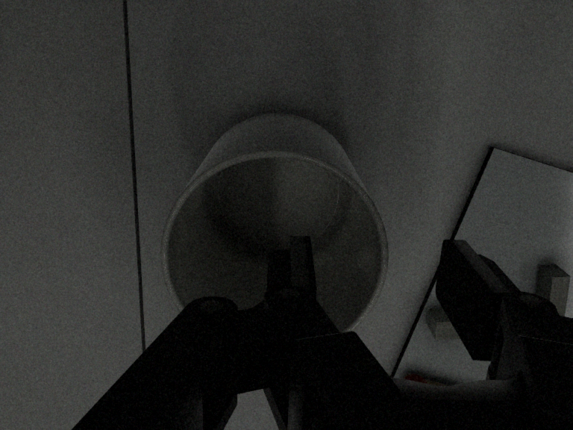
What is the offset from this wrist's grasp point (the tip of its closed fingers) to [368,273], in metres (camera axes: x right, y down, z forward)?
(0.003, 0.006, 0.028)

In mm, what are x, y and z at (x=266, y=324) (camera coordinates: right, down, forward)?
(-5, 26, 121)

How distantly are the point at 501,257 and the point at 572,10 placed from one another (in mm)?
128

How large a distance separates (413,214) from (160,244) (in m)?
0.140

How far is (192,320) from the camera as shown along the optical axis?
0.111m

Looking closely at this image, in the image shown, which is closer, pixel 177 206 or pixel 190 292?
pixel 177 206

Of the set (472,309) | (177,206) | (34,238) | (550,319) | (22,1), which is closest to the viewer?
(550,319)

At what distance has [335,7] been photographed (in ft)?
0.799

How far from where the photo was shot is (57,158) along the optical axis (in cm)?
26.6

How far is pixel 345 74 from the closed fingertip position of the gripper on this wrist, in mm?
120

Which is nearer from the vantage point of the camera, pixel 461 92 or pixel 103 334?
pixel 461 92

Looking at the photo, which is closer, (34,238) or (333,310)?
(333,310)

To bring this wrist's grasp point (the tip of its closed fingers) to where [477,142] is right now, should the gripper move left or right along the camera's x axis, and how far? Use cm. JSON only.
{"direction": "right", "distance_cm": 7.0}

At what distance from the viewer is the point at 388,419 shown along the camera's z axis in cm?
7.7

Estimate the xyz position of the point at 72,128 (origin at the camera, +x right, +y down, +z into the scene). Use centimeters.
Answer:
(-11.0, -4.5, 26.1)

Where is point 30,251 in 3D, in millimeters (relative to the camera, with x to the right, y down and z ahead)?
(-142, 20, 283)

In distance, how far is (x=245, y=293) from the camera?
0.767 feet

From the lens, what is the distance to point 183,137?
0.263m

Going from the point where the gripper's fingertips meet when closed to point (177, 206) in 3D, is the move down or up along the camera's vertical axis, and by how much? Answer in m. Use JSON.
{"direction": "up", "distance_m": 0.019}

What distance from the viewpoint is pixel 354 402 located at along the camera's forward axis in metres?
0.082

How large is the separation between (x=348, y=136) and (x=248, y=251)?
0.265 ft

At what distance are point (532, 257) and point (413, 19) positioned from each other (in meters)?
0.143

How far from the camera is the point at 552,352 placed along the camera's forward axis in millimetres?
97

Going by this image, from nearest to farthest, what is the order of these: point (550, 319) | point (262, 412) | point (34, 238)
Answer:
point (550, 319), point (34, 238), point (262, 412)

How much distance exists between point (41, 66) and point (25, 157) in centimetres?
4.8

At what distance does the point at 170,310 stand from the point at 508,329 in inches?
8.56

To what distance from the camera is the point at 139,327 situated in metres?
0.299
